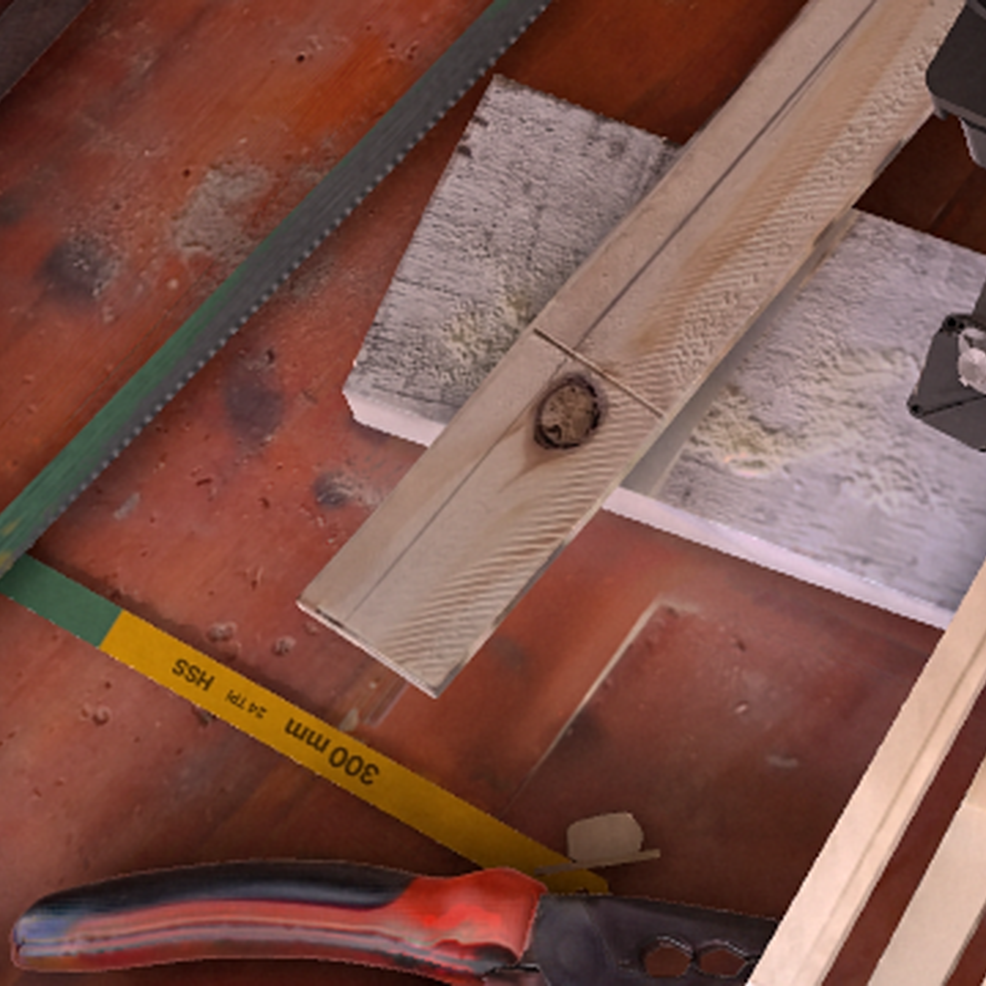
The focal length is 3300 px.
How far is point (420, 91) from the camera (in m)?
0.93
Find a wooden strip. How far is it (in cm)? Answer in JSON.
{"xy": [907, 757], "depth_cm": 81.7}
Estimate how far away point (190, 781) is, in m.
0.89
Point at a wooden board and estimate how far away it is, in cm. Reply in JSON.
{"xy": [442, 549], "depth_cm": 84.1}
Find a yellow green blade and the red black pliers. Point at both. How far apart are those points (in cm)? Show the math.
Yellow green blade: at (135, 639), depth ≈ 89.7 cm
Red black pliers: at (488, 918), depth ≈ 84.3 cm
Gap across the image ≈ 12.3 cm
Depth gap = 89.7 − 84.3 = 5.4 cm
Total distance = √(gap across the image² + depth gap²) = √(12.3² + 5.4²) = 13.4 cm
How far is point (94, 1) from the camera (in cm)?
96.0
